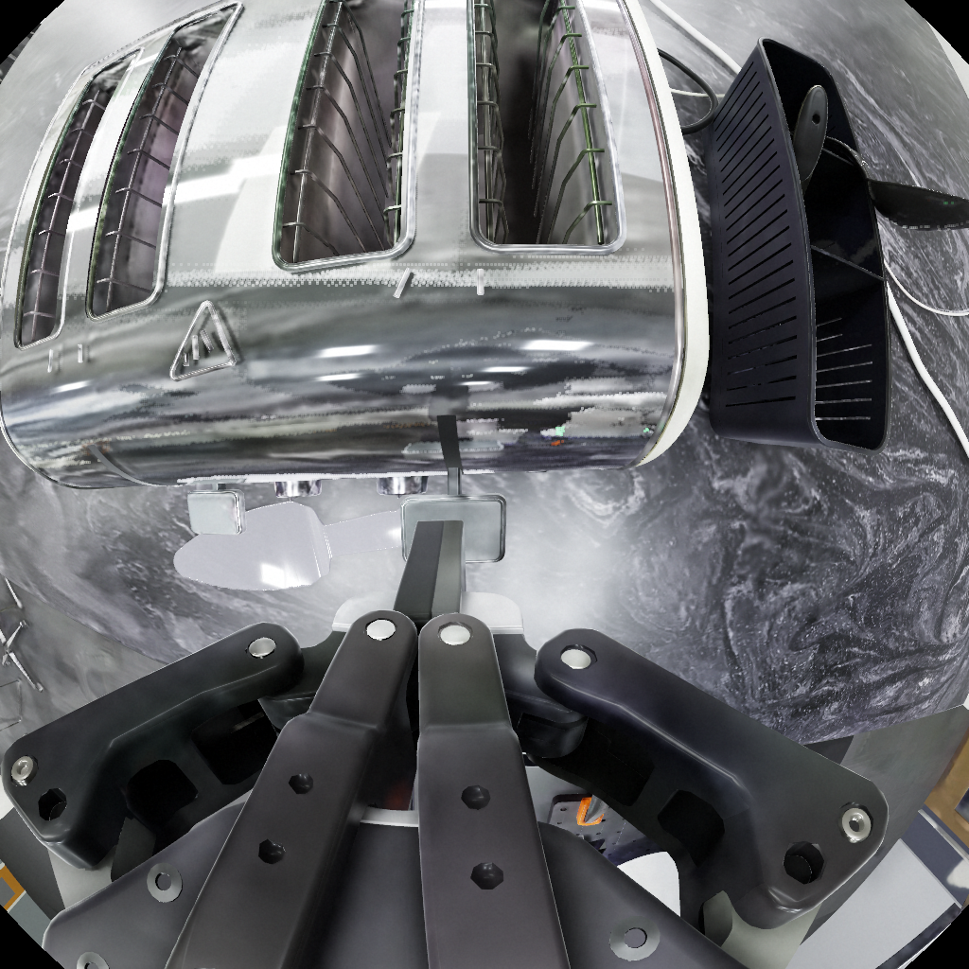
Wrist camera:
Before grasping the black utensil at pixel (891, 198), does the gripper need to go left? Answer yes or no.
no
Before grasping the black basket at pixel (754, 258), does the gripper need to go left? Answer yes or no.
no
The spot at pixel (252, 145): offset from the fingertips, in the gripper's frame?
Measured from the fingertips in the tool frame, the spot at pixel (252, 145) lies 5.3 centimetres left, 11.4 centimetres up and 1.8 centimetres forward.
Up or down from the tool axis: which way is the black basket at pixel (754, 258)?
In the gripper frame, the vertical direction toward the black basket at pixel (754, 258) is up.
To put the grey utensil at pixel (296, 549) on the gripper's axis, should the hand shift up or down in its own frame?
To aim directly at the grey utensil at pixel (296, 549), the end effector must shift, in its own frame, down.
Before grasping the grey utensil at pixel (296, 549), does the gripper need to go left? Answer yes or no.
yes
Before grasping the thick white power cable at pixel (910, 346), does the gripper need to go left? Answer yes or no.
no
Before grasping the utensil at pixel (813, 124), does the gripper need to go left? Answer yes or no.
no
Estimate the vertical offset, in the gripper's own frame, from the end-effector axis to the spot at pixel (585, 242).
In the gripper frame, the vertical correction needed to align with the spot at pixel (585, 242) is 8.3 centimetres up.
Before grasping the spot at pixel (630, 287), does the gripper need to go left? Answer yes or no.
no
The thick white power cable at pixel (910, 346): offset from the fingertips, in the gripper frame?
The TCP reaches the thick white power cable at pixel (910, 346) after a tool-frame translation of 38.9 centimetres right, 7.6 centimetres up and 18.0 centimetres forward.
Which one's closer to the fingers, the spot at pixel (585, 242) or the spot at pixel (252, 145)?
The jaws are nearer to one of the spot at pixel (585, 242) and the spot at pixel (252, 145), namely the spot at pixel (585, 242).
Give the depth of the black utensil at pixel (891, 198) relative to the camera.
The estimated depth of the black utensil at pixel (891, 198) from the camera is 11.0 centimetres.
